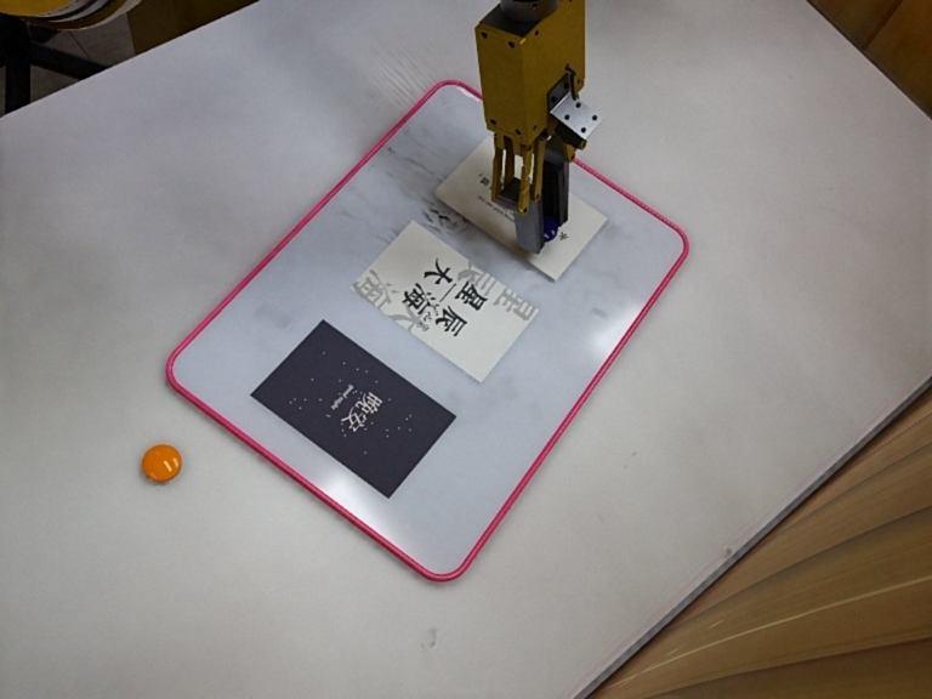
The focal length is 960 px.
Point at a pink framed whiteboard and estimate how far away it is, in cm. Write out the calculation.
Position in the image: (483, 452)
Edge pixels: (304, 217), (572, 418)
Size in the image = sqrt((572 - 304)**2 + (418 - 217)**2) = 335 px
Physical size ~ 30.0 cm
Depth = focal length * physical size / size in the image = 960 * 30.0 / 335 = 86.0 cm
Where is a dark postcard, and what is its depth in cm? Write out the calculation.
Position in the image: (346, 392)
Edge pixels: (287, 356), (422, 457)
Size in the image = sqrt((422 - 287)**2 + (457 - 356)**2) = 169 px
Physical size ~ 14.2 cm
Depth = focal length * physical size / size in the image = 960 * 14.2 / 169 = 80.7 cm
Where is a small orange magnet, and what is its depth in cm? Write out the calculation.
Position in the image: (154, 462)
Edge pixels: (142, 462), (181, 462)
Size in the image = 181 - 142 = 39 px
Physical size ~ 3.0 cm
Depth = focal length * physical size / size in the image = 960 * 3.0 / 39 = 73.8 cm
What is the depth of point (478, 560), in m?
0.776
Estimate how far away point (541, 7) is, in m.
0.666
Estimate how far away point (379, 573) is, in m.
0.759
